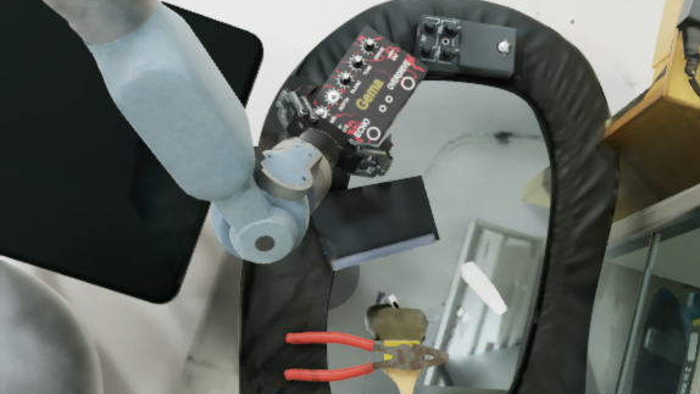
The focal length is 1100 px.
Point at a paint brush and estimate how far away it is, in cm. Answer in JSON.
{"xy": [389, 323], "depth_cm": 133.0}
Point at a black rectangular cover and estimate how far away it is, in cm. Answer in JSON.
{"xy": [372, 222], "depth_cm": 134.3}
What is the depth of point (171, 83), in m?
0.905
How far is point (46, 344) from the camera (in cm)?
146.5
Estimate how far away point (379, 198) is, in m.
1.349
